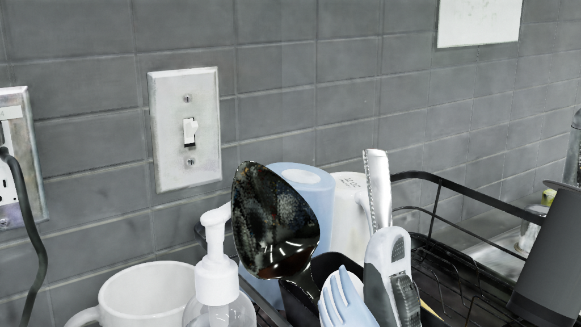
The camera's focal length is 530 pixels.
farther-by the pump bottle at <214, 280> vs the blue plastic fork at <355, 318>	4.9 centimeters
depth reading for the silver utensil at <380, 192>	34.4 centimeters
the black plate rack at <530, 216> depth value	53.1 centimeters
